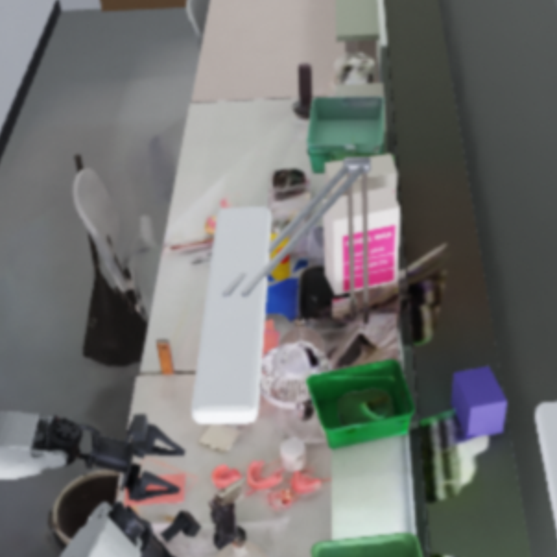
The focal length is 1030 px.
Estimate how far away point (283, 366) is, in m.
2.01
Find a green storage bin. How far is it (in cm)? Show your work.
Pixel: (327, 393)
Opposite edges: (317, 413), (409, 393)
Size in the image = √((409 - 317)² + (413 - 393)²) = 94 px
True size ≈ 17.6 cm
Depth = focal length × true size / size in the image = 1030 × 17.6 / 94 = 192.9 cm
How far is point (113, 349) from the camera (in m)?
3.48
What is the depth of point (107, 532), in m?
1.59
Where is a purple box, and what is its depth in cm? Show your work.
Pixel: (485, 399)
Opposite edges: (472, 369), (485, 434)
Size in the image = √((485 - 472)² + (434 - 369)²) = 66 px
True size ≈ 12.1 cm
Depth = focal length × true size / size in the image = 1030 × 12.1 / 66 = 188.8 cm
